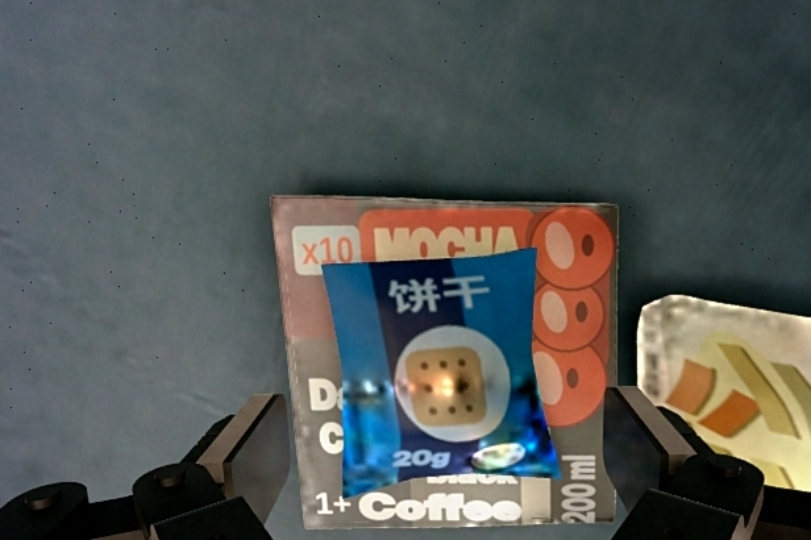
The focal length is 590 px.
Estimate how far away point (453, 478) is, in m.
0.208
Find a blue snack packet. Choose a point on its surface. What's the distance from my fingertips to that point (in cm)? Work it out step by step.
Where the fingertips would meet: pixel (444, 421), depth ≈ 15.0 cm
Blue snack packet: pixel (407, 377), depth ≈ 19.3 cm
Ahead = object depth - fingertip depth = 19.3 - 15.0 = 4.3 cm
Right of the fingertips ≈ -1.1 cm
Down from the fingertips ≈ -0.4 cm
Straight-line distance = √(ahead² + right² + down²) = √(4.3² + (-1.1)² + (-0.4)²) = 4.5 cm
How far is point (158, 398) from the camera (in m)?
0.237
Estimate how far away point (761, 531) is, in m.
0.093
